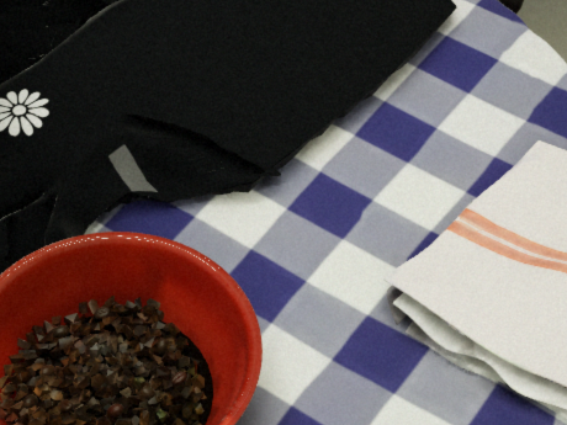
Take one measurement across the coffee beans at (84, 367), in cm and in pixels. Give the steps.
Actual size ≈ 11.6 cm
Edges: (4, 367), (208, 367)
Size in pixels = 208 − 4 = 204 px
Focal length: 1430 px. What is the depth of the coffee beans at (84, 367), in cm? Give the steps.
Distance = focal length × actual size / size in pixels = 1430 × 11.6 / 204 = 81.3 cm
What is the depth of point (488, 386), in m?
0.84
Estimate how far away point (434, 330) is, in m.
0.85
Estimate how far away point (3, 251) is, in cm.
86.9
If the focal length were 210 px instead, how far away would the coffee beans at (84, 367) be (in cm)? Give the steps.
Distance = focal length × actual size / size in pixels = 210 × 11.6 / 204 = 11.9 cm
